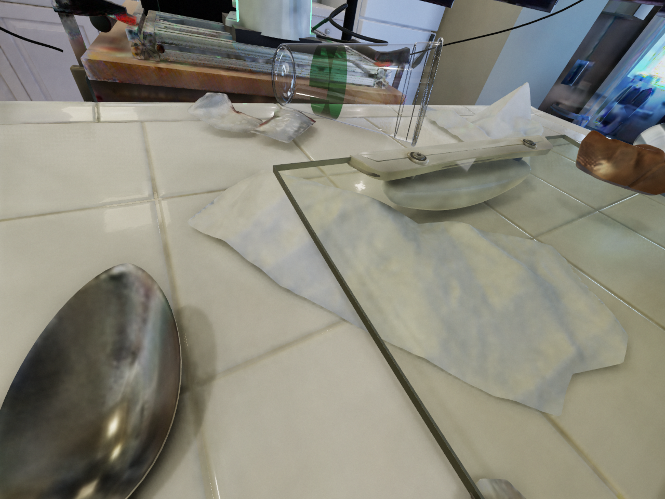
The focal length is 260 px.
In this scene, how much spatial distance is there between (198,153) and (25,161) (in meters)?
0.092

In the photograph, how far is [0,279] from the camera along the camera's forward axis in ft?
0.333

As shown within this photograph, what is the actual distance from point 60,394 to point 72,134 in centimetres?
19.3

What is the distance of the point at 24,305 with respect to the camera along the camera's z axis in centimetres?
9.6

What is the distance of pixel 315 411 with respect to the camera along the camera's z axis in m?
0.088

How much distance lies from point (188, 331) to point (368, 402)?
0.072 metres

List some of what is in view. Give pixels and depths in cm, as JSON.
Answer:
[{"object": "clear container", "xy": [379, 73], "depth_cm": 22.1}, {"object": "crumpled packet", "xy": [280, 128], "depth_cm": 21.9}]

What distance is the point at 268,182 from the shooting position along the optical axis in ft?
0.508

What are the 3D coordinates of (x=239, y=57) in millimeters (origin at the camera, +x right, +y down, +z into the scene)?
(-175, -359, 489)

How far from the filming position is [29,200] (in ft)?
0.435

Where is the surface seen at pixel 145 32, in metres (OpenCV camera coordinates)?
(-0.297, -0.344, 0.414)

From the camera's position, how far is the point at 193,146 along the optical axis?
7.78 inches

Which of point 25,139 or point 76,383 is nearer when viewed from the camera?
point 76,383

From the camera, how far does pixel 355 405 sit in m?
0.091

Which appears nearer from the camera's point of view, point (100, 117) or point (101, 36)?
point (100, 117)

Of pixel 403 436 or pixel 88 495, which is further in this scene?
pixel 403 436

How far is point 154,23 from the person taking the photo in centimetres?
46.8

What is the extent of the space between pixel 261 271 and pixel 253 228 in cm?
2.2
